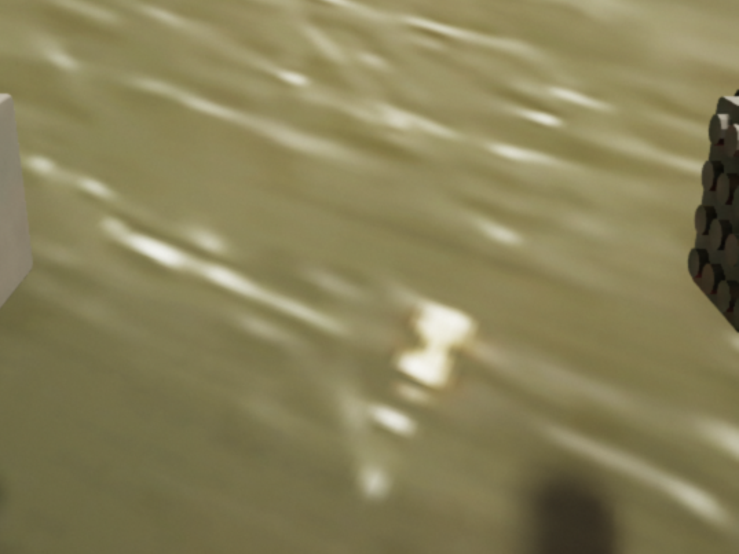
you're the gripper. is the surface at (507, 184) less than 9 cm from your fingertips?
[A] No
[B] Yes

[B]

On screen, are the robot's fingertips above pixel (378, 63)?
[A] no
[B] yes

[A]

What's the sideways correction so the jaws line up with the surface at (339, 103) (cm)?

Left: 0.2 cm.

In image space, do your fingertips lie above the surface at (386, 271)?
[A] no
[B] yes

[B]

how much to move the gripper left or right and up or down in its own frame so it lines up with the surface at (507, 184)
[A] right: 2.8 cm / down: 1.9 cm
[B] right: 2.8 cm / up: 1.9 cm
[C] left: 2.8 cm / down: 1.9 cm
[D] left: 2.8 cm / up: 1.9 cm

[A]

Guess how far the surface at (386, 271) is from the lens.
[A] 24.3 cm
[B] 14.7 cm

[B]

